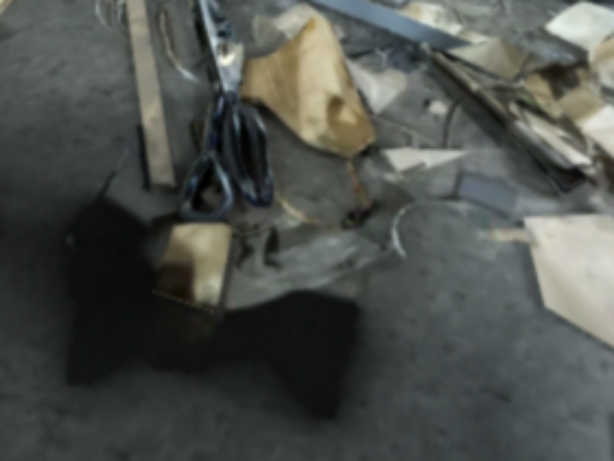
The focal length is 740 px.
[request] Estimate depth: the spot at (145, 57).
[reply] 564 millimeters
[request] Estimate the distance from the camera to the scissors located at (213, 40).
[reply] 568 millimeters
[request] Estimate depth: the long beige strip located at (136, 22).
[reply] 584 millimeters
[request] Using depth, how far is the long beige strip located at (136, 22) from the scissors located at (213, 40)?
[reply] 70 millimeters
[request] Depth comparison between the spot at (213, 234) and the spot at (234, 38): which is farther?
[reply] the spot at (234, 38)
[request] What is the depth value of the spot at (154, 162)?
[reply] 511 millimeters
